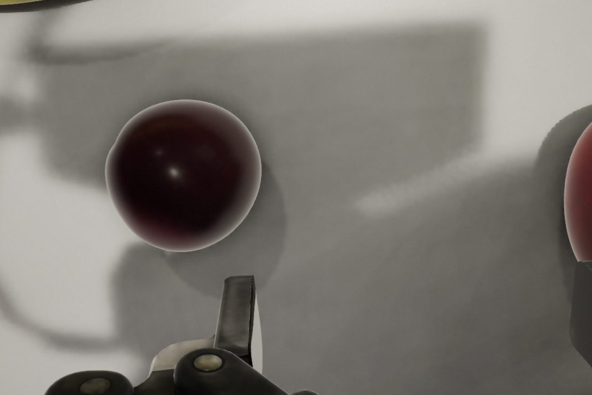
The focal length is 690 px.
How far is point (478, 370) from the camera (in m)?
0.281
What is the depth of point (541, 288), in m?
0.271
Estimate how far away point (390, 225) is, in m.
0.264
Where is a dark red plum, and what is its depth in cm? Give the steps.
Pixel: (156, 190)
Edges: (115, 208), (253, 139)
Size in the image = sqrt((253 - 115)**2 + (208 - 139)**2) = 154 px
Real size ~ 5.0 cm
Depth = focal length * real size / size in the image = 690 * 5.0 / 154 = 22.4 cm
